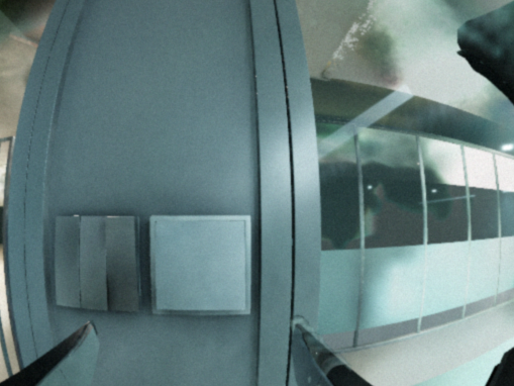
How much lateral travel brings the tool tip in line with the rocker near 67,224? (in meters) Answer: For the rocker near 67,224: 0.130 meters left.
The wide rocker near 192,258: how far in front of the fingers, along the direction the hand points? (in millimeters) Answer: 116 millimeters or so.
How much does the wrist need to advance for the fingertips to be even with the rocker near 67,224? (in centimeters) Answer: Roughly 13.2 centimeters ahead of the tips.
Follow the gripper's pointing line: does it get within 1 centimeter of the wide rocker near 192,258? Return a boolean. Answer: False
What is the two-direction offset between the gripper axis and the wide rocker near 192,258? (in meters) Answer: Move 0.010 meters left and 0.028 meters down.
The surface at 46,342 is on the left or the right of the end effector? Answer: Left for the surface at 46,342.
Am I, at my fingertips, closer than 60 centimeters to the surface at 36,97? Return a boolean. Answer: True
